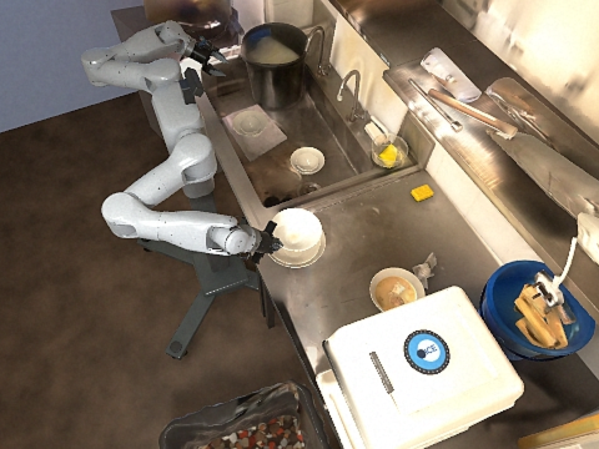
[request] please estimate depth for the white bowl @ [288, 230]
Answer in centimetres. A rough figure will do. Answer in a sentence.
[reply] It's roughly 156 centimeters from the lens.
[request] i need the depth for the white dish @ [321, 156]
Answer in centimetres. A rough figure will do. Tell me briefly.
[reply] Roughly 198 centimeters from the viewpoint.
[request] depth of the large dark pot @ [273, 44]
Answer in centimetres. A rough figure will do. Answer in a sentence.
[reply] The large dark pot @ [273, 44] sits about 213 centimeters away.
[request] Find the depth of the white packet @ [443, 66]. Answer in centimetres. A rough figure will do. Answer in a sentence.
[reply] It's about 120 centimeters away.
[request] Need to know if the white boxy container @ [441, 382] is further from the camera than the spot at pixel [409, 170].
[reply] no
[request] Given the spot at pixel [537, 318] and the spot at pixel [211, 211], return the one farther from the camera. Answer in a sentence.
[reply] The spot at pixel [211, 211] is farther.
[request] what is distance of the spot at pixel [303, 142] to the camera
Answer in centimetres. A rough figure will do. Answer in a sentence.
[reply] That's 210 centimeters.
